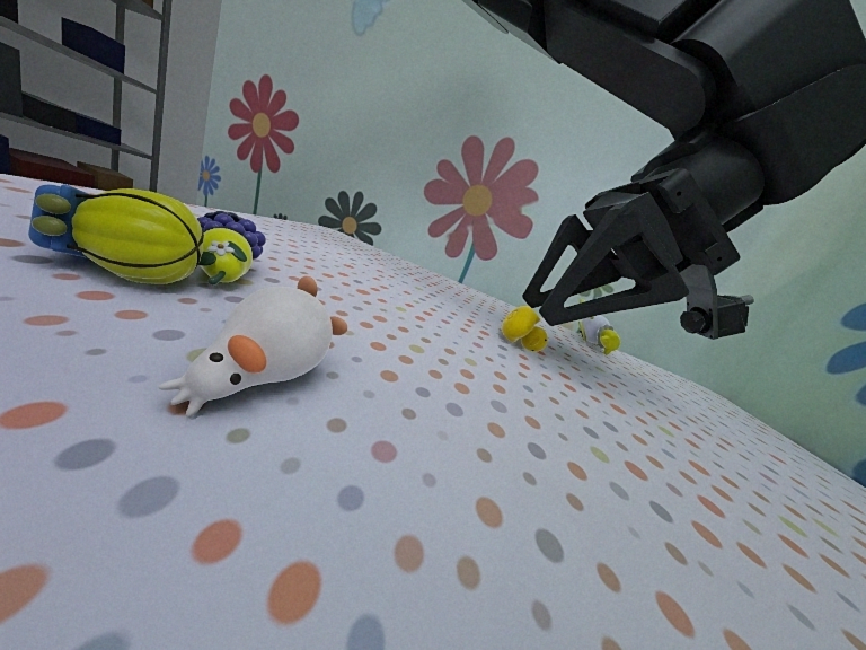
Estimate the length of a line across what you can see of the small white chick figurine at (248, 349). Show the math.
Physical span ≈ 2.0 cm
Opposite edges: (226, 320), (272, 382)
Span in pixels = √((272 − 226)² + (382 − 320)²) = 77 px
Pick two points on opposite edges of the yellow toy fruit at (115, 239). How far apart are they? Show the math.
Physical span ≈ 2.9 cm
Opposite edges: (110, 271), (124, 188)
Span in pixels = √((124 − 110)² + (271 − 188)²) = 84 px
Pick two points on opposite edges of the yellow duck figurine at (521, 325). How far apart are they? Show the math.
Physical span ≈ 3.7 cm
Opposite edges: (509, 313), (543, 347)
Span in pixels = √((543 − 509)² + (347 − 313)²) = 48 px
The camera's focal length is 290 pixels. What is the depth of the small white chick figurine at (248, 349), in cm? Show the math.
Depth = focal length × physical span ÷ span in pixels = 290 × 2.0 ÷ 77 = 7.5 cm
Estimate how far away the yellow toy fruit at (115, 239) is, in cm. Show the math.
Depth = focal length × physical span ÷ span in pixels = 290 × 2.9 ÷ 84 = 10.0 cm
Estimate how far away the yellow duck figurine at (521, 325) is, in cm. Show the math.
Depth = focal length × physical span ÷ span in pixels = 290 × 3.7 ÷ 48 = 22.4 cm
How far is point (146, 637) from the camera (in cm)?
3.7
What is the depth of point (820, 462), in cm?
25.4
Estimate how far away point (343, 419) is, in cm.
8.5
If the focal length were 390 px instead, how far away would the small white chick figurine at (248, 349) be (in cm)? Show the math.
Depth = focal length × physical span ÷ span in pixels = 390 × 2.0 ÷ 77 = 10.1 cm
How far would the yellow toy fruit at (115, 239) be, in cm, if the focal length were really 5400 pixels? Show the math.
Depth = focal length × physical span ÷ span in pixels = 5400 × 2.9 ÷ 84 = 186.4 cm
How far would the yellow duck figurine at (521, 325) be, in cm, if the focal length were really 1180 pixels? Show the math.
Depth = focal length × physical span ÷ span in pixels = 1180 × 3.7 ÷ 48 = 91.0 cm
